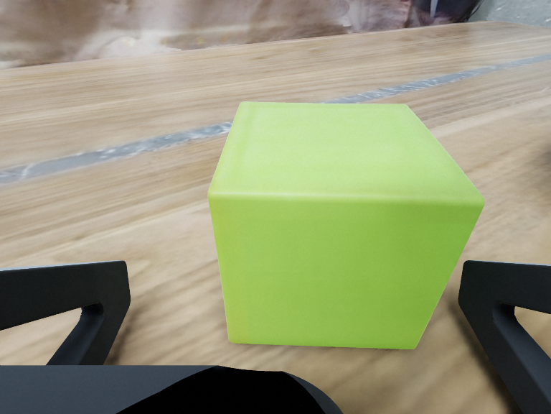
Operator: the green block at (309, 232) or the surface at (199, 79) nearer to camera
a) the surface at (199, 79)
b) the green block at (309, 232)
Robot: b
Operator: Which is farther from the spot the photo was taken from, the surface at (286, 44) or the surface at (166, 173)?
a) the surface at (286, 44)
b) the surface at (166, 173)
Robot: a
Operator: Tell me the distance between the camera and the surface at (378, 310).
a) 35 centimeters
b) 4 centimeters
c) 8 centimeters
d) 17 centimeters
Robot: c
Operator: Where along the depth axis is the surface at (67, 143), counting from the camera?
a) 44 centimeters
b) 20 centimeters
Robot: b
